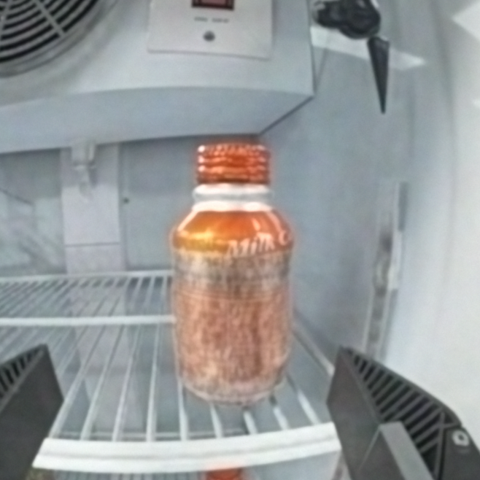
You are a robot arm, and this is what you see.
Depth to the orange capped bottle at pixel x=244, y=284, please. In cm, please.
13.8 cm
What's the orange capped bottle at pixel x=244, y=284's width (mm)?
59 mm
